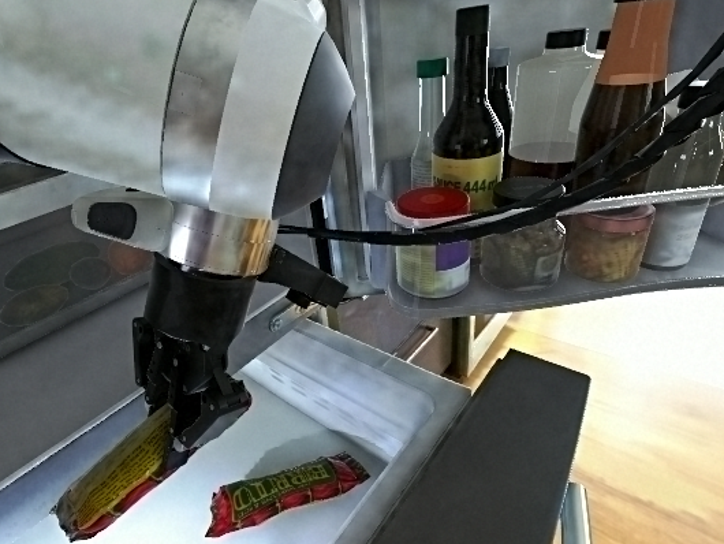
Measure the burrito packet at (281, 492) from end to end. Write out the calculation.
Physical size ≈ 17.5 cm
Edge pixels: (211, 514), (365, 468)
Apparent size = √((365 − 211)² + (514 − 468)²) = 161 px
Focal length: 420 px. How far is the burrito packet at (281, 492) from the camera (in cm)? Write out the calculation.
Depth = focal length × physical size ÷ apparent size = 420 × 17.5 ÷ 161 = 45.7 cm
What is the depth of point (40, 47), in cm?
14.2
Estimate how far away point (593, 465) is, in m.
1.185
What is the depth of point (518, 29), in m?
0.448
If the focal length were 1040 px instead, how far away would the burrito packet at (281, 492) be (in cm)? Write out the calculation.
Depth = focal length × physical size ÷ apparent size = 1040 × 17.5 ÷ 161 = 113.0 cm
